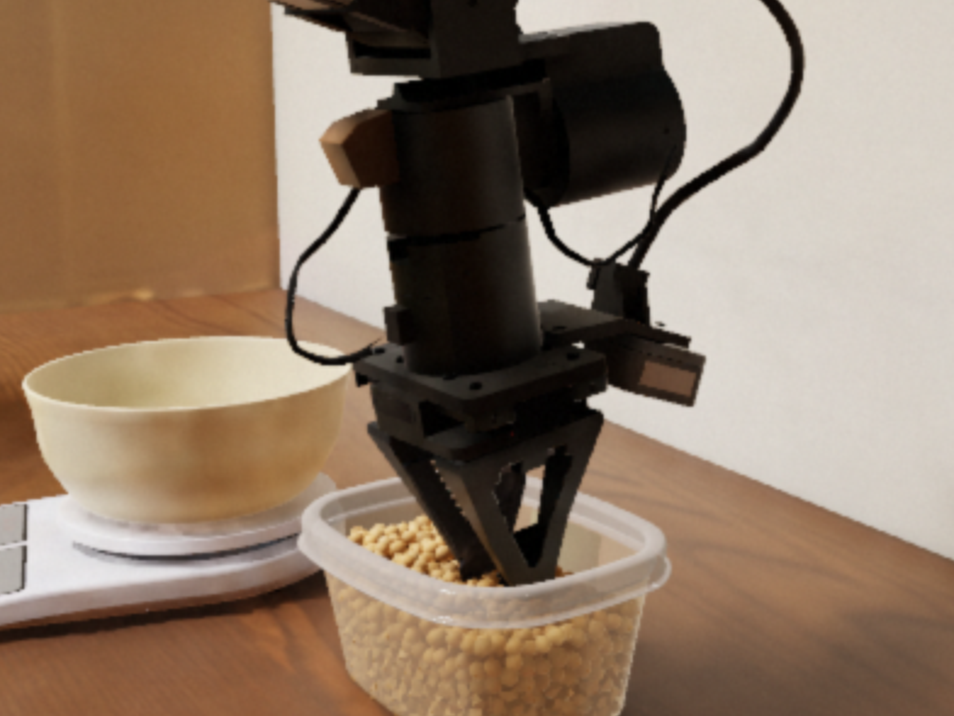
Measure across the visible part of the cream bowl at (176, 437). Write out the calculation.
Physical size ≈ 14.9 cm
Opposite edges: (39, 441), (342, 420)
Apparent size = √((342 − 39)² + (441 − 420)²) = 304 px
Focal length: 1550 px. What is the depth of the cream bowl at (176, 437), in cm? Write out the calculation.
Distance = focal length × physical size / apparent size = 1550 × 14.9 / 304 = 76.0 cm
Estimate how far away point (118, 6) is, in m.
1.565
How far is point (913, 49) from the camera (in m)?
0.832
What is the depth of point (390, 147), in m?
0.588
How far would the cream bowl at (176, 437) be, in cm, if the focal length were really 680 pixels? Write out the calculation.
Distance = focal length × physical size / apparent size = 680 × 14.9 / 304 = 33.3 cm
